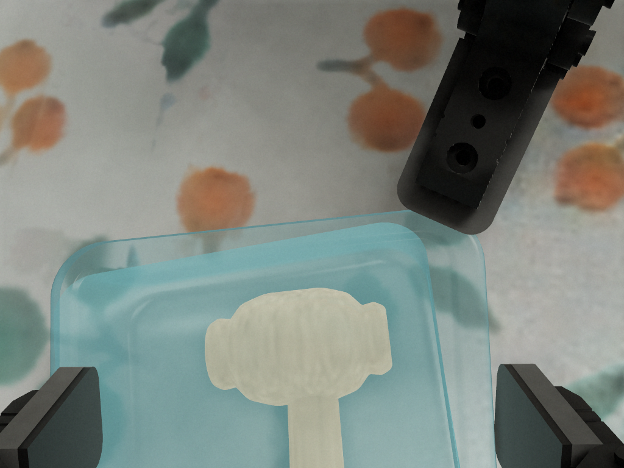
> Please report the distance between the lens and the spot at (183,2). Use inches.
9.6 in
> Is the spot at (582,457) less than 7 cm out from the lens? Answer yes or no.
no
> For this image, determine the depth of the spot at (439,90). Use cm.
14.5 cm
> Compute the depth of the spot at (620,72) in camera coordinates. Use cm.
21.6 cm
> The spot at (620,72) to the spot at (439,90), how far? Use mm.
102 mm
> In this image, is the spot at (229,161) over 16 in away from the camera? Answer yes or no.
no
